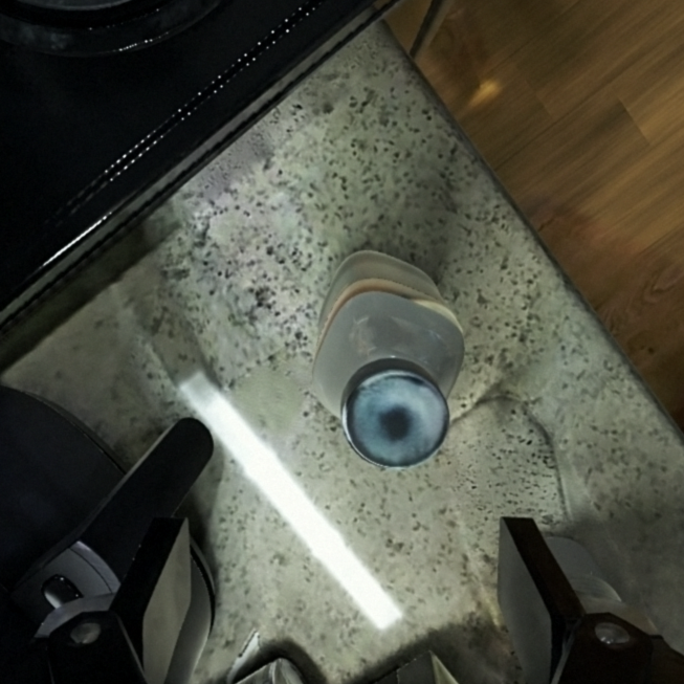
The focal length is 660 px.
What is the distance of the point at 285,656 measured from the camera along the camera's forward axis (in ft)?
1.651

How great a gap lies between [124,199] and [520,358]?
271 mm

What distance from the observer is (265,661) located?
19.86 inches

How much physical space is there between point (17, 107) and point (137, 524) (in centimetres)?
24.0

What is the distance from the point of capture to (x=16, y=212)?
0.375 meters

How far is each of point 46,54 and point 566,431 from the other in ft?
1.312

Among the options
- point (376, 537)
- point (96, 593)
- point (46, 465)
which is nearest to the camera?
point (96, 593)

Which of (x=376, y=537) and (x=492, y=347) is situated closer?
(x=492, y=347)

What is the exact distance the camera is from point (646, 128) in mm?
1225

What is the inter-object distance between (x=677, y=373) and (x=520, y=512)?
40.60 inches

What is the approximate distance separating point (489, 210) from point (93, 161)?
244 millimetres

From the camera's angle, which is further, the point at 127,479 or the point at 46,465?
the point at 46,465

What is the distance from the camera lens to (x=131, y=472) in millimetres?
361

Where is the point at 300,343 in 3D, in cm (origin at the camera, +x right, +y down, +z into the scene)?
(-2.9, 0.0, 44.4)

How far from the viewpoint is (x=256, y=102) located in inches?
14.10

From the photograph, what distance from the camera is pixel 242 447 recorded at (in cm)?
46.3

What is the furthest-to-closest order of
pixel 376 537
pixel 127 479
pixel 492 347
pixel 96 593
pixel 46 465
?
pixel 376 537
pixel 492 347
pixel 46 465
pixel 127 479
pixel 96 593

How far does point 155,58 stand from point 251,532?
0.322 m

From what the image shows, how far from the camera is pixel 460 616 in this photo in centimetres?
49.2

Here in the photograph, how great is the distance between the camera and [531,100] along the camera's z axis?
3.990 feet

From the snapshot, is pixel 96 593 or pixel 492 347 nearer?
pixel 96 593

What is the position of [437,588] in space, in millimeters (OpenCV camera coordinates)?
(69, 178, 487)

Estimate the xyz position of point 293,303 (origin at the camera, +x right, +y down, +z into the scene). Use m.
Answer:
(-0.032, -0.026, 0.437)
